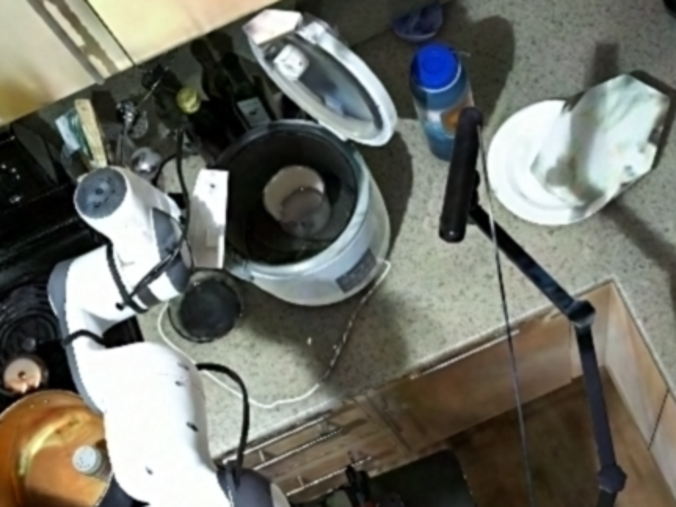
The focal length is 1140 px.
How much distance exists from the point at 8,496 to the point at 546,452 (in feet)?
4.38

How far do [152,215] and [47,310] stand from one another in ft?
2.20

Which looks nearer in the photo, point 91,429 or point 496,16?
point 91,429

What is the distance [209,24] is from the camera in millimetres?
1462

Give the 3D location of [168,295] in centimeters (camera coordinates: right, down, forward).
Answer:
(-21.2, 5.3, 143.4)

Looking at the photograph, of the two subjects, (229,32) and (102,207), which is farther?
(229,32)

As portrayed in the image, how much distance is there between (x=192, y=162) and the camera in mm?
2100

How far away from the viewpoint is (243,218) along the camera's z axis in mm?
1963

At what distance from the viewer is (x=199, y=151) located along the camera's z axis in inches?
77.26

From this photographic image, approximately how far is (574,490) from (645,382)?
609 mm

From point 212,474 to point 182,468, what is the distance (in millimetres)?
36

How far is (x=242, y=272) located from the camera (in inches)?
70.12

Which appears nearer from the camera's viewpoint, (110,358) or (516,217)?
(110,358)

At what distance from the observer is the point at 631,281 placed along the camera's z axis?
73.31 inches

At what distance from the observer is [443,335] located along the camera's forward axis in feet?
6.22

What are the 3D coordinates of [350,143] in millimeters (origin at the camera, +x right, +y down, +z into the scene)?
(20, -175, 1820)

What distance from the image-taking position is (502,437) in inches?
107.39
